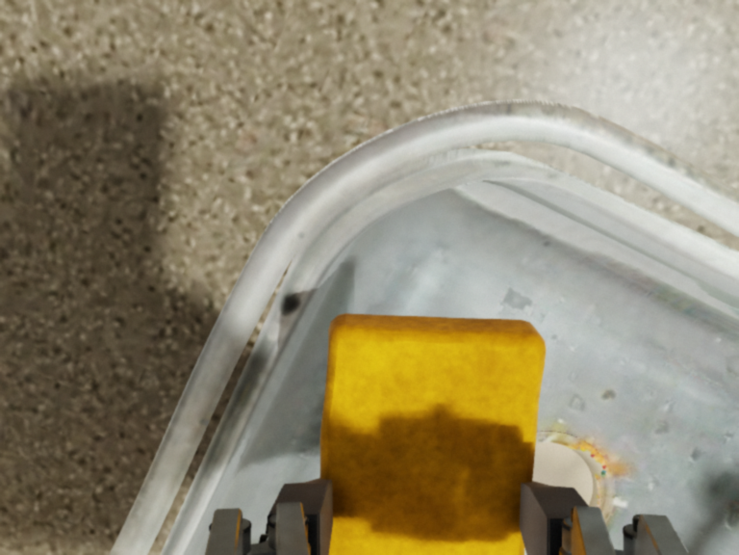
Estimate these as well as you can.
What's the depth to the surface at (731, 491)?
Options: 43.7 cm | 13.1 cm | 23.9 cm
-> 43.7 cm
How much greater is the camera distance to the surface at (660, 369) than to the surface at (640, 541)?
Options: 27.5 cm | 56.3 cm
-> 27.5 cm
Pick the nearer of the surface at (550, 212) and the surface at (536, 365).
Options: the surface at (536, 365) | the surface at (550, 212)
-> the surface at (536, 365)
